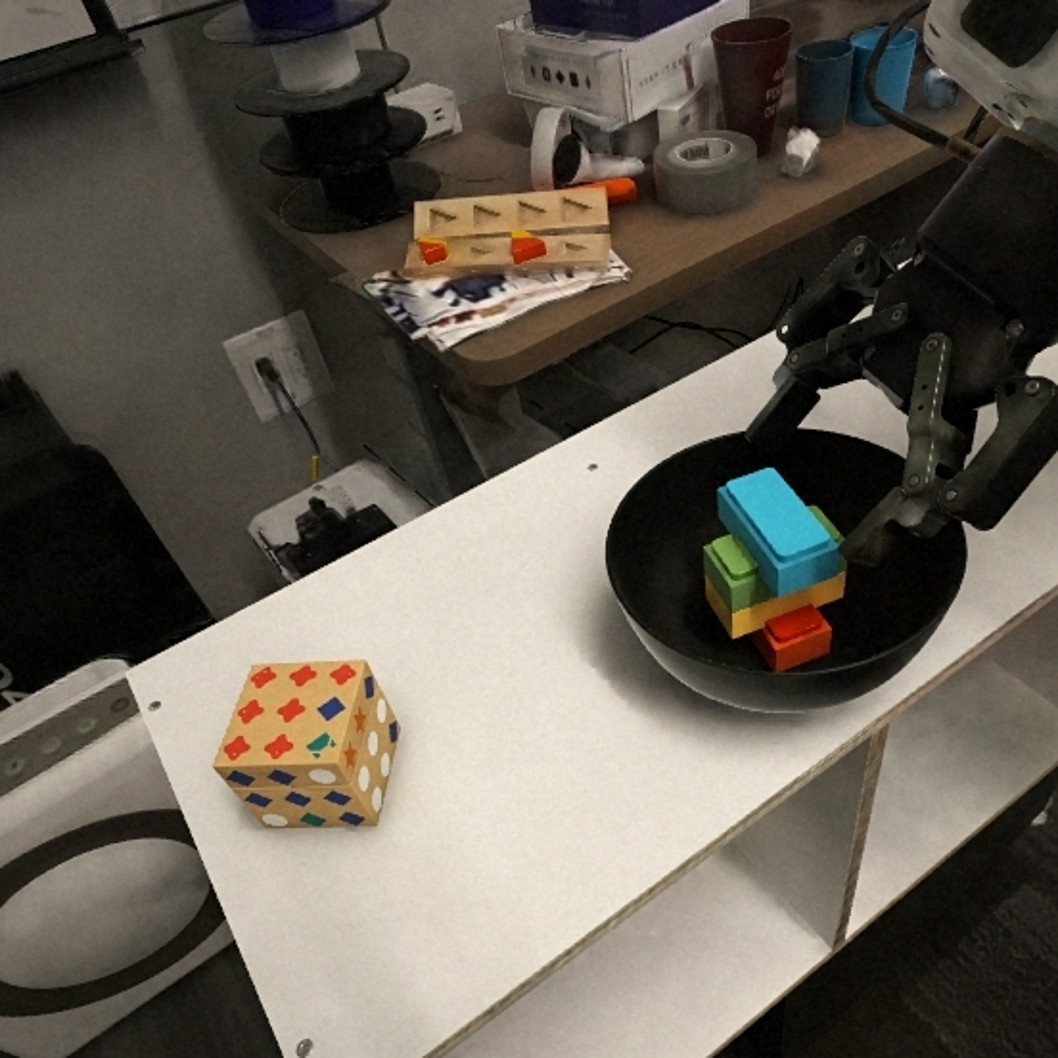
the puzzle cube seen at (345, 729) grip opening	3.3 inches.
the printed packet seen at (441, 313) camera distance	35.2 inches.
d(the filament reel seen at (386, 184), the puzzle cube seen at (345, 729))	36.4 inches.
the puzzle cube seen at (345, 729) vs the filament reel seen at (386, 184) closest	The puzzle cube.
